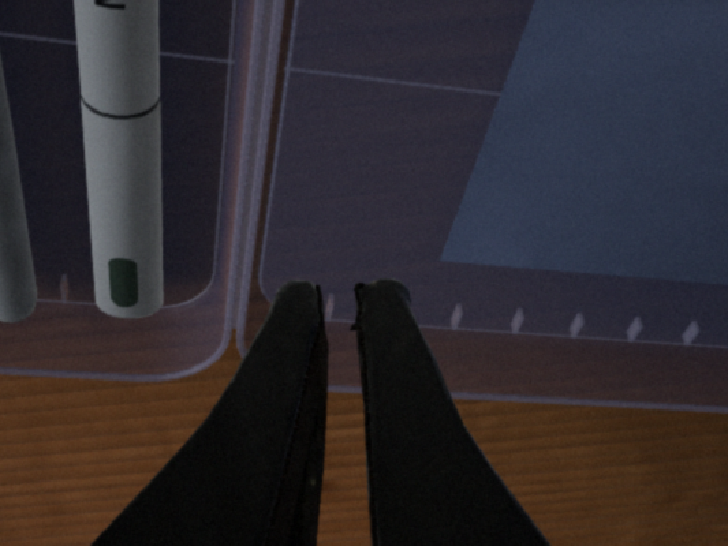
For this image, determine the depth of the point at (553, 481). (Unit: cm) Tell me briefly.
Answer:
The camera is 26.4 cm from the point at (553, 481).
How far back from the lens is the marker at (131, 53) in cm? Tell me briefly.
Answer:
Approximately 12.4 cm.
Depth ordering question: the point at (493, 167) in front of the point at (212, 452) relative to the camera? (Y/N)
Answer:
N
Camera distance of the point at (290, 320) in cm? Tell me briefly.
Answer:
Approximately 10.1 cm.
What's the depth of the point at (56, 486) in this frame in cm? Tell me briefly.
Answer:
Looks like 25.1 cm.
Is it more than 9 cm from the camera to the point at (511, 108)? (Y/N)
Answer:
Y
